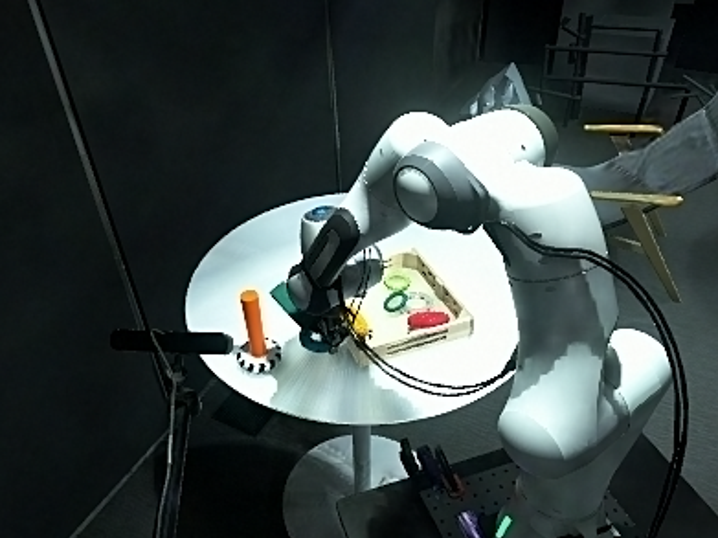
3D dist the toy at column 256, row 360 to the spot at pixel column 134, row 257 ... 0.94m
the toy at column 256, row 360 camera depth ... 1.36m
Euclidean distance the spot at pixel column 423, row 199 to the spot at pixel column 52, row 199 ... 1.38m
the spot at pixel column 52, row 199 depth value ... 1.69m
nearer to lens (the spot at pixel column 204, row 443 / the spot at pixel column 423, row 199) ... the spot at pixel column 423, row 199
the spot at pixel column 197, row 22 distance to camera ... 2.07m
